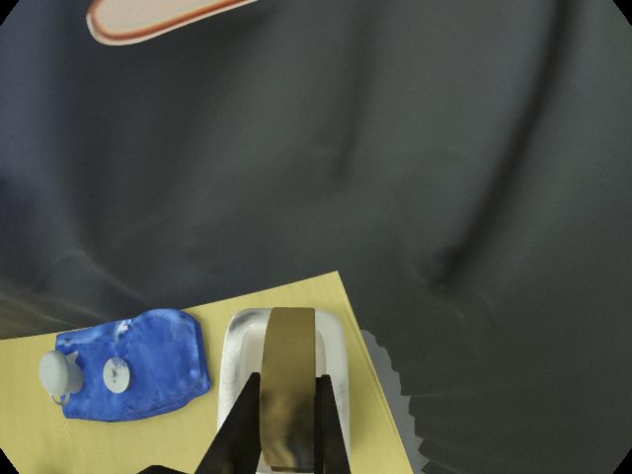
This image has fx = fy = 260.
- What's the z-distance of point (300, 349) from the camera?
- I'd estimate 0.108 metres.
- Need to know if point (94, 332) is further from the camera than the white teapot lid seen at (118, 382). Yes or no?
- Yes
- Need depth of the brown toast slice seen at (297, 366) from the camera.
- It's about 0.101 metres away.
